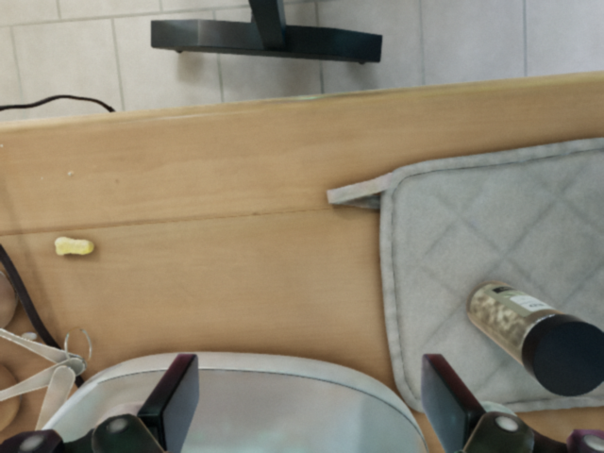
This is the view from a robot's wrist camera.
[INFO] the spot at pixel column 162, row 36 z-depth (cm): 97.0
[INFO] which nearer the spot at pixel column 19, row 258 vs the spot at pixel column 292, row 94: spot at pixel column 19, row 258
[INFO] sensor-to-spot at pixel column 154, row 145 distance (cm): 27.7
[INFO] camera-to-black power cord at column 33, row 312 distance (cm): 27.7
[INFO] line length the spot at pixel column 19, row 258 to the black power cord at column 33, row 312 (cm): 4.7
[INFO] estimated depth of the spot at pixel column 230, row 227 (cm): 28.4
